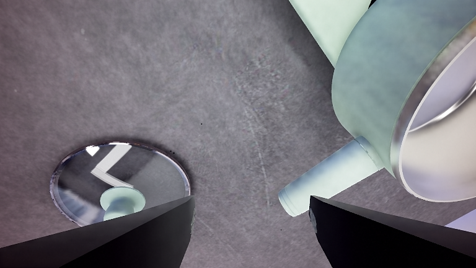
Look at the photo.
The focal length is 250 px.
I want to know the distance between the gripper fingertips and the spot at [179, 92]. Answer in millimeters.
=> 172 mm.
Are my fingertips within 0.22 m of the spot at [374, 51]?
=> Yes.
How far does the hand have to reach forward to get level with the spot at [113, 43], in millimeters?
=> 130 mm.
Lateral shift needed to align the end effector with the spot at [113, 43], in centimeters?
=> 11.7 cm to the left.
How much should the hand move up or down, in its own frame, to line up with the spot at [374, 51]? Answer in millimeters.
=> 71 mm up.
